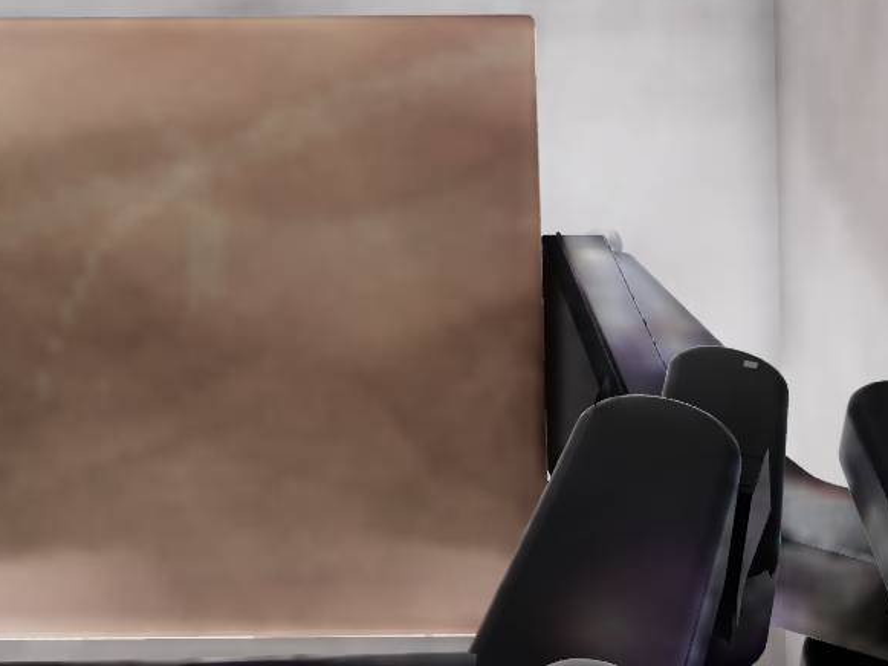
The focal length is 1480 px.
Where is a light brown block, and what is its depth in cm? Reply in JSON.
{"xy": [150, 252], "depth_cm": 14.0}
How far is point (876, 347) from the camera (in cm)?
18.9
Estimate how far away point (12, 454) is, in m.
0.14
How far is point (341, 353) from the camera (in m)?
0.14
